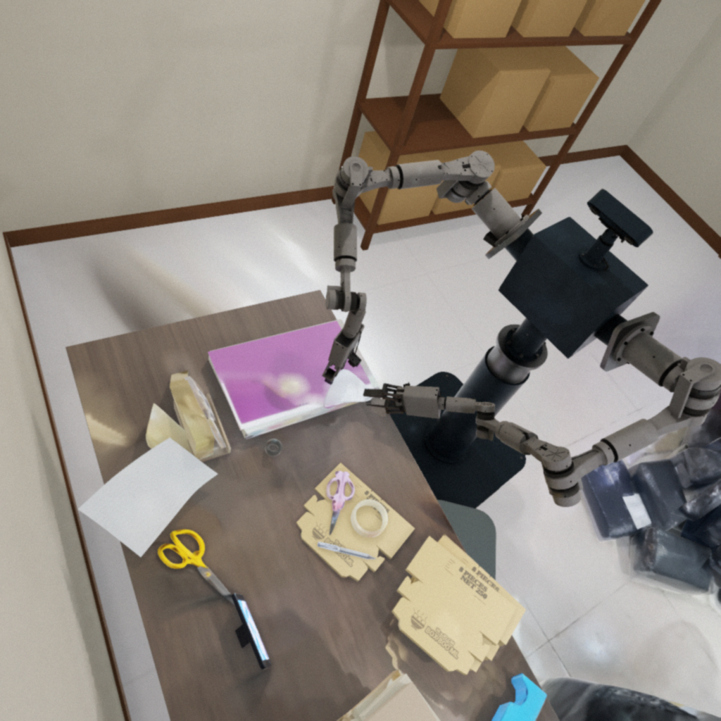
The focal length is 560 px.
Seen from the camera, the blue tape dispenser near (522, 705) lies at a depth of 1.24m.
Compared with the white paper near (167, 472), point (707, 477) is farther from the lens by 1.16m.
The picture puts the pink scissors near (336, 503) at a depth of 1.44m.
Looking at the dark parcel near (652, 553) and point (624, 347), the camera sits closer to point (624, 347).
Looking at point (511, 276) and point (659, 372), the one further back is point (511, 276).
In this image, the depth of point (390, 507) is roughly 1.48m.
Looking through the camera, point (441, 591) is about 1.33m away.
